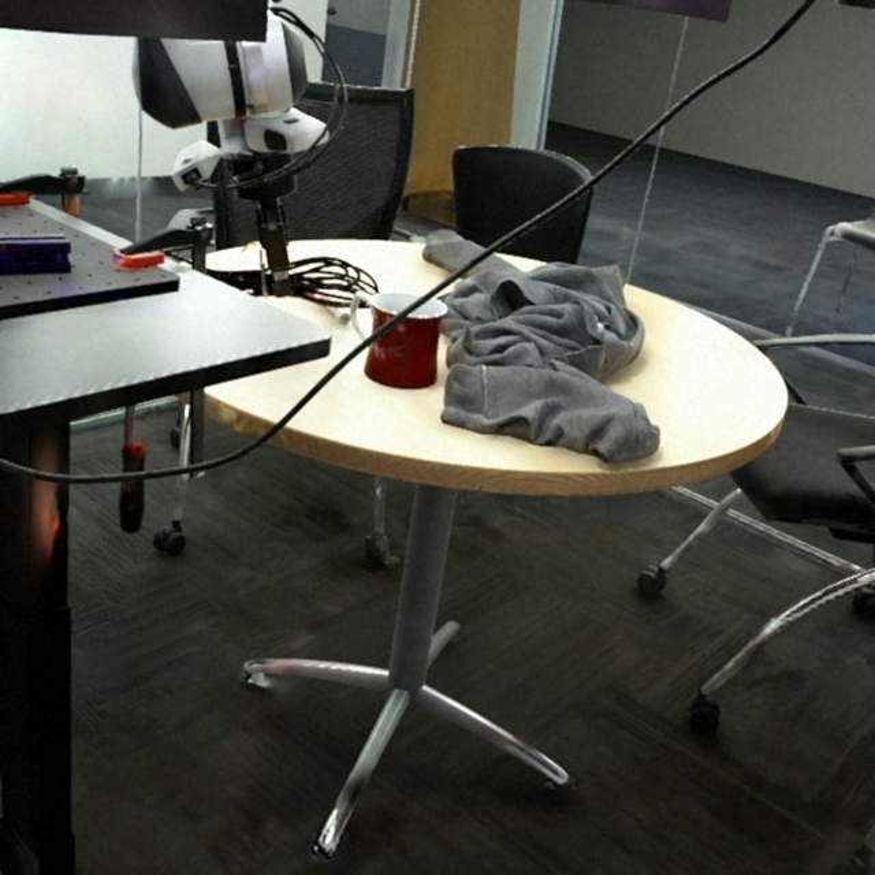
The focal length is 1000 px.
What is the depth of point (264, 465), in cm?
258.8
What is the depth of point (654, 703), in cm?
192.0
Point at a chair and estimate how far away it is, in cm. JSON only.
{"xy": [803, 454], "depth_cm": 183.8}
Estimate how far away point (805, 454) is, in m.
1.840
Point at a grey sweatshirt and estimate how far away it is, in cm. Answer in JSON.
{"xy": [550, 334], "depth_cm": 122.0}
